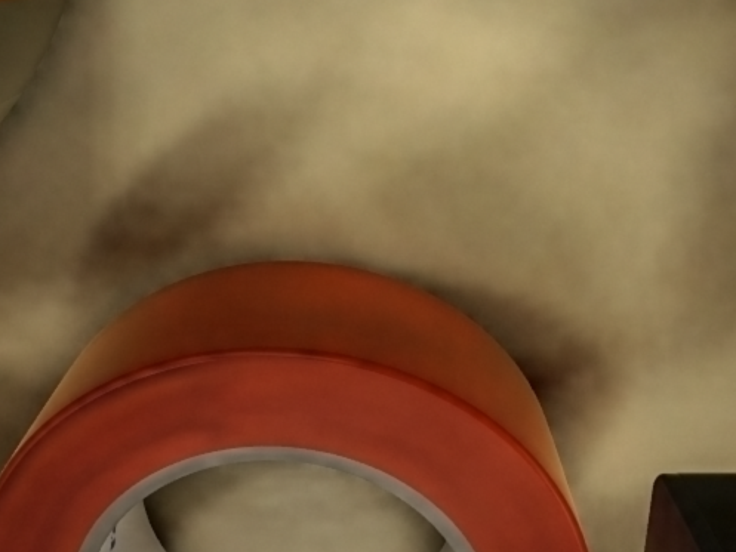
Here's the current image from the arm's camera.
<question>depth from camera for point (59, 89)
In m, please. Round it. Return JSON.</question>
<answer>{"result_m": 0.08}</answer>
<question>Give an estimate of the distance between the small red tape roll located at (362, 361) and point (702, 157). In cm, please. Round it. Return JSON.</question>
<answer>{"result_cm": 4}</answer>
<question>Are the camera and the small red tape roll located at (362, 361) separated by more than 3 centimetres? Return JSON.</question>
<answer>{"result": true}</answer>
